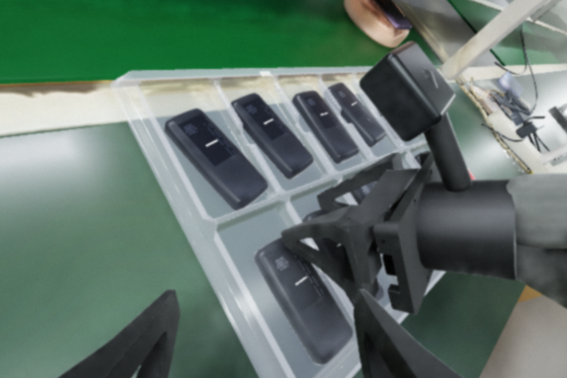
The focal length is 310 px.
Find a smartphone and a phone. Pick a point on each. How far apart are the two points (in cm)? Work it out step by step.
Smartphone: pixel (398, 18), depth ≈ 62.7 cm
Phone: pixel (303, 312), depth ≈ 25.5 cm
Gap across the image ≈ 52.6 cm
Depth gap = 62.7 - 25.5 = 37.2 cm
Distance = √(gap across the image² + depth gap²) = √(52.6² + 37.2²) = 64.4 cm
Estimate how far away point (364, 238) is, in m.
0.170
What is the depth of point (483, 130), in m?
0.707
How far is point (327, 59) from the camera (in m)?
0.518
